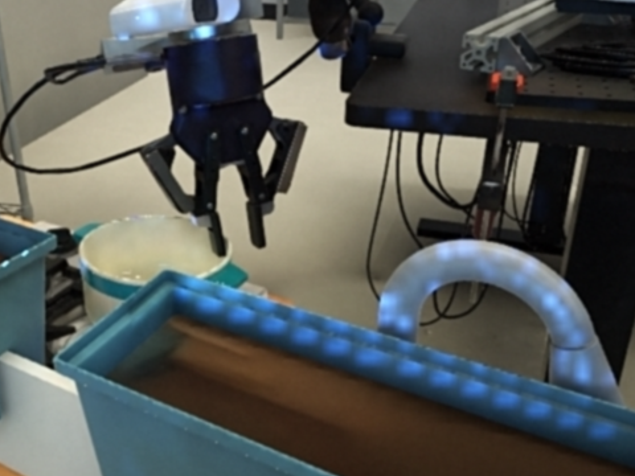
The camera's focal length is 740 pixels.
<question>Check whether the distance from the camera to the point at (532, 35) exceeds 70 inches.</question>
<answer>no</answer>
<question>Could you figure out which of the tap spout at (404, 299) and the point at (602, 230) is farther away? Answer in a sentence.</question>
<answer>Measured from the camera, the farther of the tap spout at (404, 299) and the point at (602, 230) is the point at (602, 230).</answer>
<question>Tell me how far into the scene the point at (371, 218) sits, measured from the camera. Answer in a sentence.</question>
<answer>Measured from the camera, the point at (371, 218) is 84.5 inches away.</answer>
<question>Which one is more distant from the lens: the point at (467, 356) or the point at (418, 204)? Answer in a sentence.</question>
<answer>Of the point at (467, 356) and the point at (418, 204), the one with the larger depth is the point at (418, 204).</answer>
